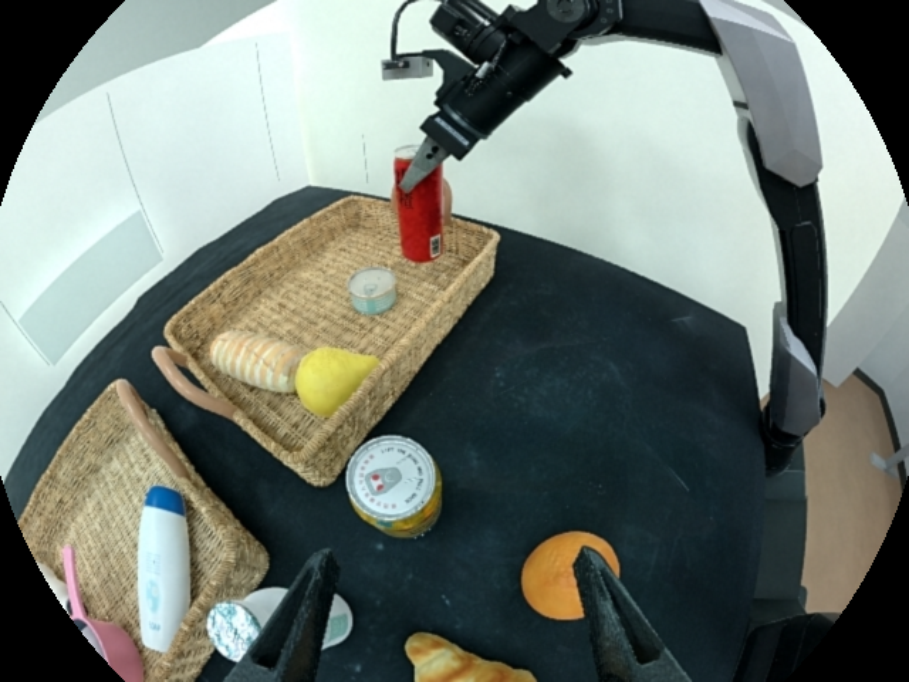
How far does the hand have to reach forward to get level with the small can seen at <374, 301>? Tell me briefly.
Looks like 30.8 centimeters.
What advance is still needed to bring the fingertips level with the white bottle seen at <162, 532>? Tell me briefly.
4.0 centimeters forward.
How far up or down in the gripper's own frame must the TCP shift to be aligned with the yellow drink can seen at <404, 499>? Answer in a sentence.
The up/down move of the end effector in its own frame that lines it up with the yellow drink can seen at <404, 499> is 4.0 centimeters down.
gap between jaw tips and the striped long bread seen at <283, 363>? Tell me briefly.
My estimate: 26.5 centimeters.
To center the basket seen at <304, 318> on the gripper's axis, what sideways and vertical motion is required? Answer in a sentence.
The sideways and vertical offset from the gripper's axis to the basket seen at <304, 318> is 19.3 centimeters to the left and 1.8 centimeters up.
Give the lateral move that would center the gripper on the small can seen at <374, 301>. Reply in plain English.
Roughly 9.7 centimeters to the left for the small can seen at <374, 301>.
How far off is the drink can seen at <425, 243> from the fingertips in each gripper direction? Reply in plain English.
3.5 centimeters to the left, 10.5 centimeters up and 32.1 centimeters forward, relative to the hand.
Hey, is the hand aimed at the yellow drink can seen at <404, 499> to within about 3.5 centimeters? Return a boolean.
False
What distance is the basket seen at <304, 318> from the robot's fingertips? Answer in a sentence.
The fingertips are 36.5 centimeters from the basket seen at <304, 318>.
